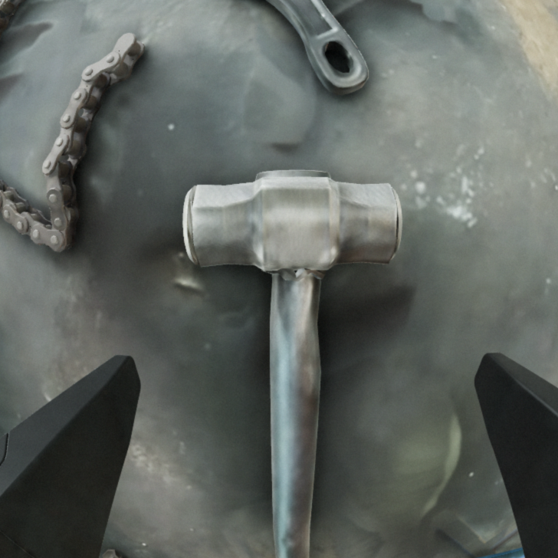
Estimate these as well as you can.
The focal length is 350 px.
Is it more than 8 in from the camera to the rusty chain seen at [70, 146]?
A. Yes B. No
B
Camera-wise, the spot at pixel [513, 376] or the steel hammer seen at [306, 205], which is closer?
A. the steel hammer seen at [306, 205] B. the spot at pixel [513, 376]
B
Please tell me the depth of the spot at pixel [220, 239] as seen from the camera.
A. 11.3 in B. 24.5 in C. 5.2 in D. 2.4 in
C
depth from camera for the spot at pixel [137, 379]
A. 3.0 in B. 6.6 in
A
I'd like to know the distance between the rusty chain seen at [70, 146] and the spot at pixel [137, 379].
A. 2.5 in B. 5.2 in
B
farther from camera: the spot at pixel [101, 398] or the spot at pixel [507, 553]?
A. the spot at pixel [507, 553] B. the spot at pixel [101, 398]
A
